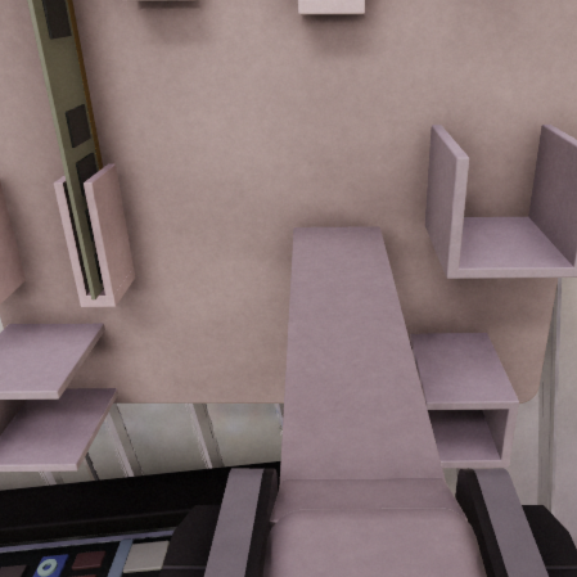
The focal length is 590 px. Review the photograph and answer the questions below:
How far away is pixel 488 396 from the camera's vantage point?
18.0 centimetres

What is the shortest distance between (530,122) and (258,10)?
0.089m

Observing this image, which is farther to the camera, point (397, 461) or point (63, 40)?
point (63, 40)

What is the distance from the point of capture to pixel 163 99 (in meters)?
0.185

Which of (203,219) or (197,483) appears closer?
(203,219)

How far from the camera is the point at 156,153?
0.193 meters

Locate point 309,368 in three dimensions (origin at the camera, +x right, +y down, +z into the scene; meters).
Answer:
(0.005, 0.017, 0.127)

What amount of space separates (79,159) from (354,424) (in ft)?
0.386

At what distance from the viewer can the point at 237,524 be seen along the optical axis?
8.1cm

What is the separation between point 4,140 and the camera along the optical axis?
0.637 feet

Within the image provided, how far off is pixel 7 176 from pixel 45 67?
5.4 centimetres

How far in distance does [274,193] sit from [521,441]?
17.5cm

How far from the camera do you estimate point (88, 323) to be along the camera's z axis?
223 millimetres

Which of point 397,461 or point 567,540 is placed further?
point 397,461

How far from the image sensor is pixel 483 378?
189 mm

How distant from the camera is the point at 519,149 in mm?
184

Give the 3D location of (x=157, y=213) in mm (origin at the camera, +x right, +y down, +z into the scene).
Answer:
(-43, -25, 202)
